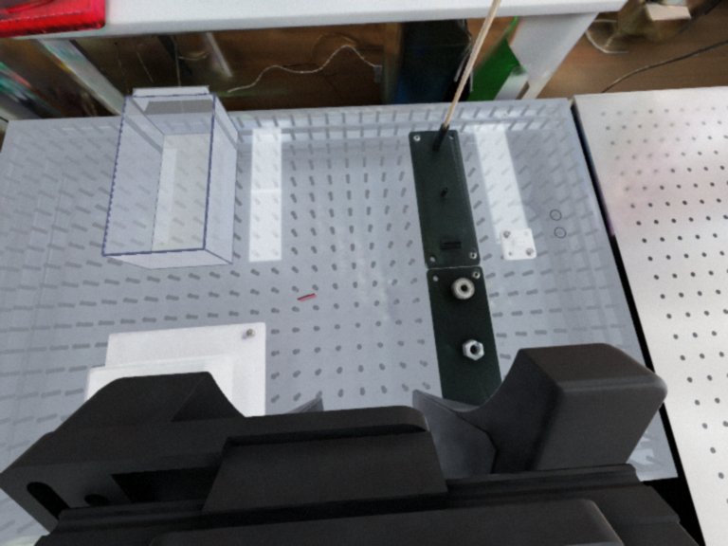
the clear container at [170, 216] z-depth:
0.33 meters.
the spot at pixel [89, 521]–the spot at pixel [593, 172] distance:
0.53 meters.
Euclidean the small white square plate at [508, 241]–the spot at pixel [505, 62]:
1.11 meters.
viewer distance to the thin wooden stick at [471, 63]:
0.24 meters.
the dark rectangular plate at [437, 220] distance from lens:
0.33 meters.
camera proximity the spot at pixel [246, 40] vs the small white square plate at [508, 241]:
The small white square plate at [508, 241].
